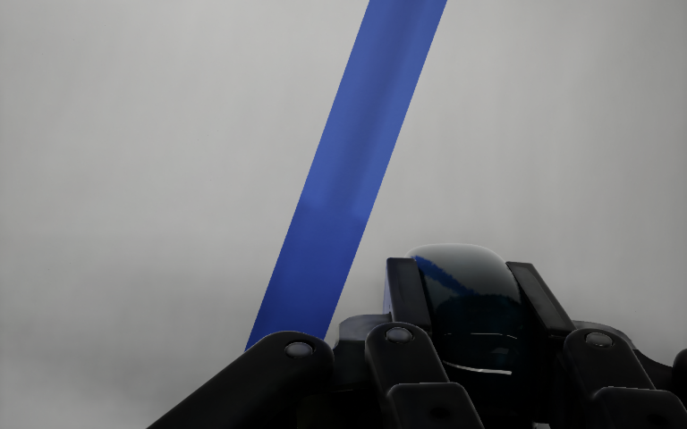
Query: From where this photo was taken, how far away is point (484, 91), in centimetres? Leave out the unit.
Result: 22.4
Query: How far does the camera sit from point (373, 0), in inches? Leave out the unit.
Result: 8.7
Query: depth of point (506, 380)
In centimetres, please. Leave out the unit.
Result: 13.9
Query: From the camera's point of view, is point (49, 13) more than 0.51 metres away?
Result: No.
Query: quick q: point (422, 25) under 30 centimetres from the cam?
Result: Yes.
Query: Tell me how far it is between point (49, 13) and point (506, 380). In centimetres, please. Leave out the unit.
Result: 17.9
